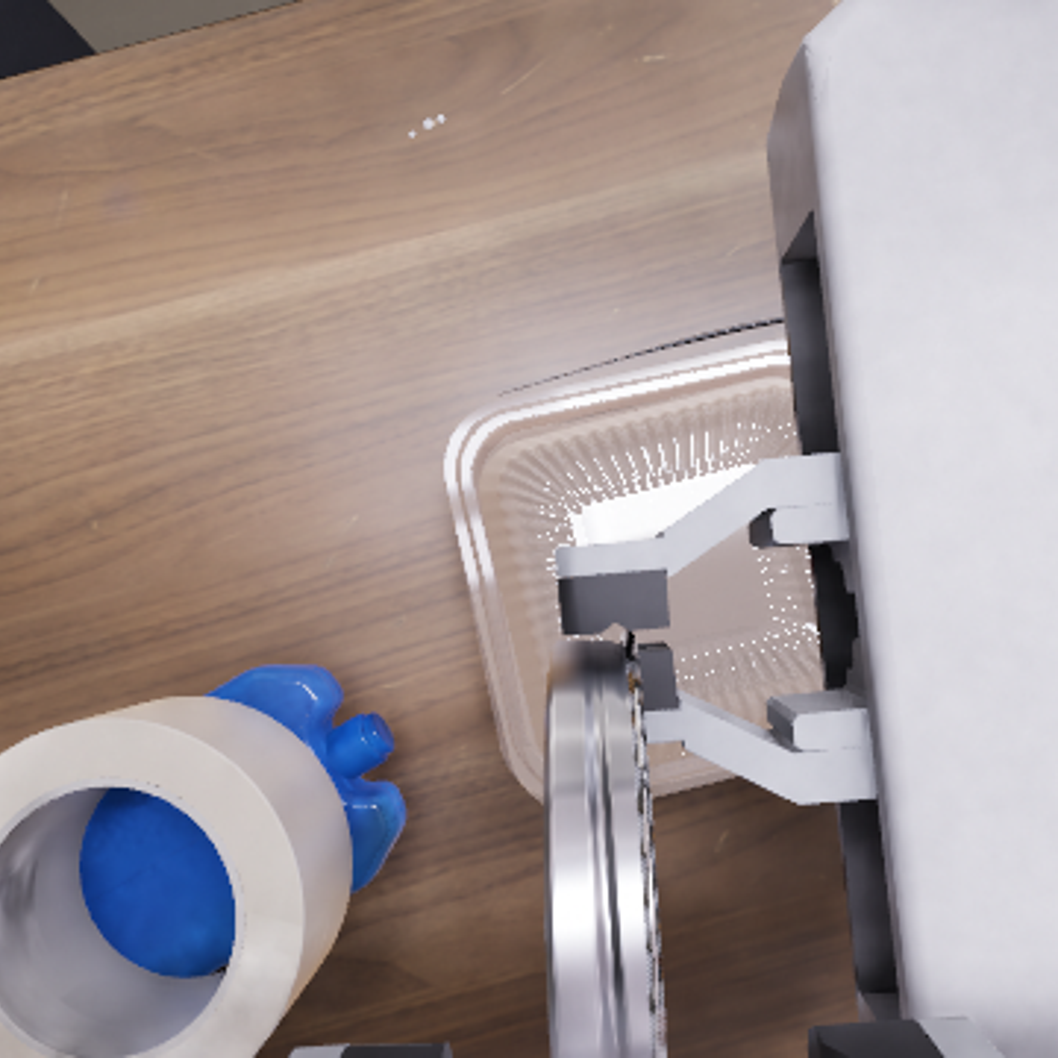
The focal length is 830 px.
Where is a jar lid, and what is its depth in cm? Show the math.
Location: (586, 836)
Edges: (543, 848), (654, 843)
Apparent span = √((654 − 543)² + (848 − 843)²) = 111 px
True span ≈ 1.4 cm
Distance = focal length × true span ÷ apparent span = 830 × 1.4 ÷ 111 = 10.5 cm
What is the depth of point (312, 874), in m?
0.25
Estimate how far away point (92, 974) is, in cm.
27.4
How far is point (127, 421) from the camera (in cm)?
32.8
